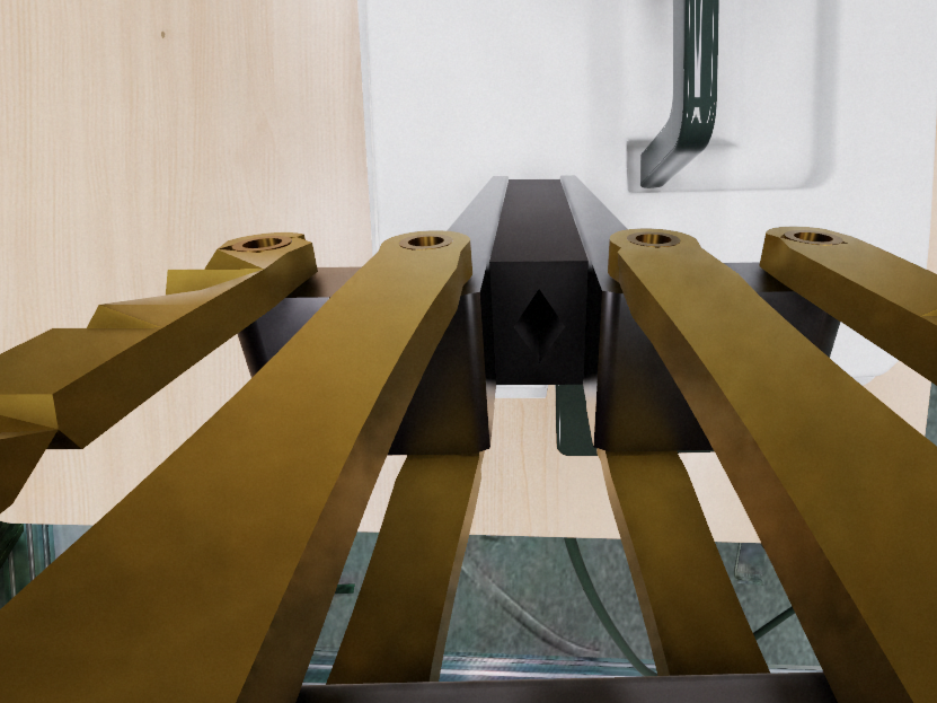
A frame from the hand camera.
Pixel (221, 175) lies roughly 24.8 cm from the fingertips.
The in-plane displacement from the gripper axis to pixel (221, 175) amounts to 18.3 cm left and 1.4 cm down.
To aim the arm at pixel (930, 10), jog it 11.7 cm right and 5.2 cm up.
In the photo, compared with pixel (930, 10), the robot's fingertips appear lower.
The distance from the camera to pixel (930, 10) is 13.9 cm.
